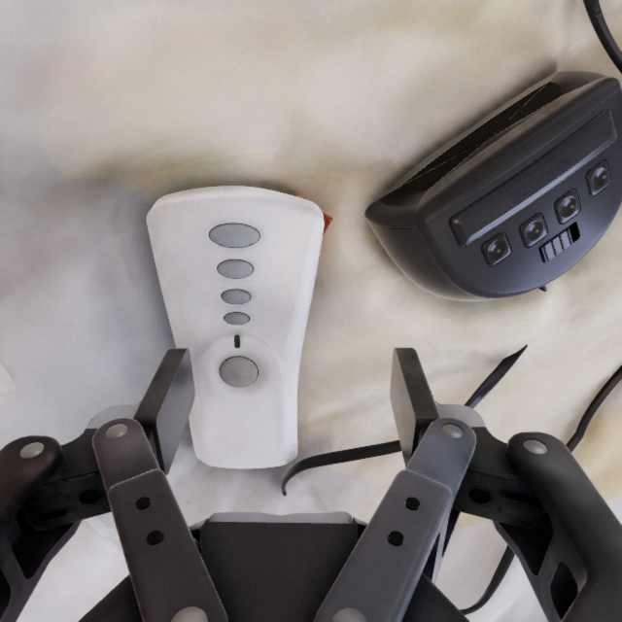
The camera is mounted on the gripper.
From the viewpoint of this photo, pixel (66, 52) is 15.3 cm away.
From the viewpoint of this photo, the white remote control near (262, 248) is 16.6 cm away.
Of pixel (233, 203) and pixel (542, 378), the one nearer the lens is pixel (233, 203).
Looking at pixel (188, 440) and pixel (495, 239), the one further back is pixel (188, 440).
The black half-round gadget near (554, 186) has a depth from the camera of 17.7 cm.
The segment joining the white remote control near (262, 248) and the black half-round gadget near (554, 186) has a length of 10.8 cm.
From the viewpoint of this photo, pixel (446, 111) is 18.8 cm away.
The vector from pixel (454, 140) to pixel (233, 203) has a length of 9.6 cm.
